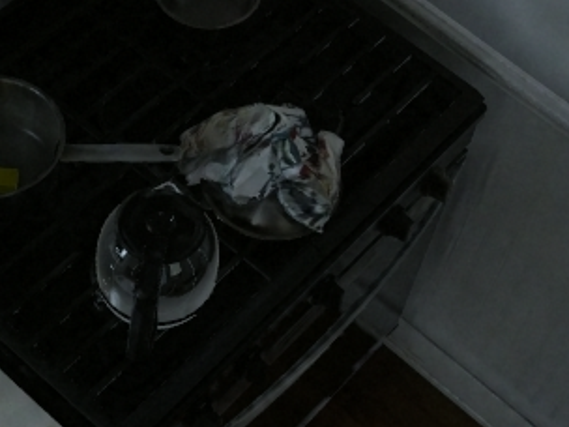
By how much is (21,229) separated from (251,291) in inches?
12.79

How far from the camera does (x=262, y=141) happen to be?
166.5cm

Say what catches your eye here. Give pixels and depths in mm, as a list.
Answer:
- glass coffee pot (161, 289): 1550 mm
- multicoloured cloth (264, 154): 1676 mm
- stove (25, 351): 1595 mm

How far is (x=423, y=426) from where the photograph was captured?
264.7 cm

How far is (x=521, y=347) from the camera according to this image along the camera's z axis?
2.403 metres

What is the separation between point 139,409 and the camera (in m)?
1.573

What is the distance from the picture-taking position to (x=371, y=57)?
1970 millimetres

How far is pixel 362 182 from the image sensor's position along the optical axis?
183.6 centimetres

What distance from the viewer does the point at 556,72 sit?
1896mm

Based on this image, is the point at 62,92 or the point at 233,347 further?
the point at 62,92

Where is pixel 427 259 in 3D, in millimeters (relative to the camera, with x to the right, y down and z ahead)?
(268, 86, 2438)

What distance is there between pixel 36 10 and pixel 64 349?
0.524 m

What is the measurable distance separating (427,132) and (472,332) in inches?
29.15

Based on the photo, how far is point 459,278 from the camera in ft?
7.882

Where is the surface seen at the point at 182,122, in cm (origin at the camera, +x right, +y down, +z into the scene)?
(-14.2, -12.6, 180.7)

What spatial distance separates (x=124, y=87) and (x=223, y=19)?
187 millimetres

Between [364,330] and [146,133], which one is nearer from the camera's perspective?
[146,133]

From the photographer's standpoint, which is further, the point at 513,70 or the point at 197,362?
the point at 513,70
